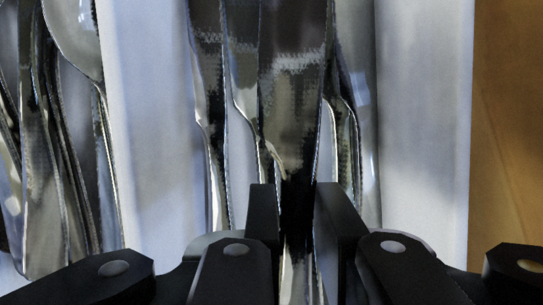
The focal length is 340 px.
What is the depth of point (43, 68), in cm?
12.6
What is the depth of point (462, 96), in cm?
9.5
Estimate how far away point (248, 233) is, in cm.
7.0
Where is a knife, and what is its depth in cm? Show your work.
Location: (292, 117)
Edge pixels: (256, 109), (321, 112)
Size in the image = √((321 - 256)² + (112 - 109)²) = 65 px
Actual size ≈ 1.9 cm
Depth = focal length · actual size / size in the image = 340 · 1.9 / 65 = 9.9 cm
